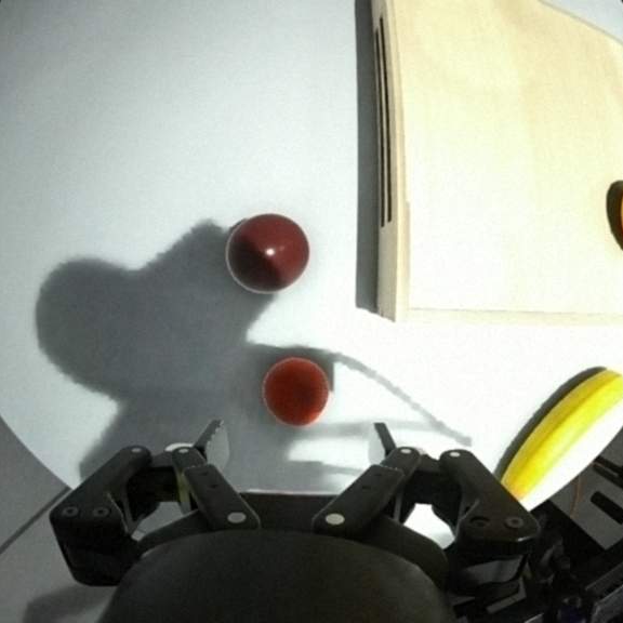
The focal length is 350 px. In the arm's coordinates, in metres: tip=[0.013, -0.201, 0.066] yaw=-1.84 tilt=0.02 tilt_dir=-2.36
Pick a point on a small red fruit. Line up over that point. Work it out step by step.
Small red fruit: at (301, 399)
Spot straight below the gripper: (299, 409)
Offset right in the image ≈ 0.001 m
Offset up in the image ≈ 0.008 m
Image right, in the arm's axes = (cos(yaw), sin(yaw)) = (cos(-1.84), sin(-1.84)) = (-0.266, -0.964)
Image up, in the arm's axes = (-sin(yaw), cos(yaw)) = (0.964, -0.266)
Move = offset right × image right + offset up × image up = 0.001 × (-0.266, -0.964) + 0.008 × (0.964, -0.266) = (0.007, -0.003) m
New position = tip + move = (0.013, -0.201) + (0.007, -0.003) = (0.020, -0.204) m
Distance to move = √(0.007² + (-0.003)²) = 0.008 m
Already lined up (within 0.02 m)? 0.008 < 0.02, so yes
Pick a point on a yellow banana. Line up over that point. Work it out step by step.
Yellow banana: at (525, 474)
Spot straight below the gripper: (299, 409)
Offset right in the image ≈ 0.188 m
Offset up in the image ≈ -0.075 m
Image right, in the arm's axes = (cos(yaw), sin(yaw)) = (cos(-1.84), sin(-1.84)) = (-0.266, -0.964)
Image up, in the arm's axes = (-sin(yaw), cos(yaw)) = (0.964, -0.266)
Move = offset right × image right + offset up × image up = 0.188 × (-0.266, -0.964) + (-0.075) × (0.964, -0.266) = (-0.122, -0.161) m
New position = tip + move = (0.013, -0.201) + (-0.122, -0.161) = (-0.109, -0.362) m
Distance to move = √((-0.122)² + (-0.161)²) = 0.202 m
Already lined up (within 0.02 m)? 0.202 ≥ 0.02, so no
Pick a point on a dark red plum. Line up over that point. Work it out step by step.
Dark red plum: at (266, 262)
Spot straight below the gripper: (299, 409)
Offset right in the image ≈ -0.019 m
Offset up in the image ≈ 0.092 m
Image right, in the arm's axes = (cos(yaw), sin(yaw)) = (cos(-1.84), sin(-1.84)) = (-0.266, -0.964)
Image up, in the arm's axes = (-sin(yaw), cos(yaw)) = (0.964, -0.266)
Move = offset right × image right + offset up × image up = -0.019 × (-0.266, -0.964) + 0.092 × (0.964, -0.266) = (0.094, -0.006) m
New position = tip + move = (0.013, -0.201) + (0.094, -0.006) = (0.107, -0.207) m
Distance to move = √(0.094² + (-0.006)²) = 0.094 m
Already lined up (within 0.02 m)? 0.094 ≥ 0.02, so no
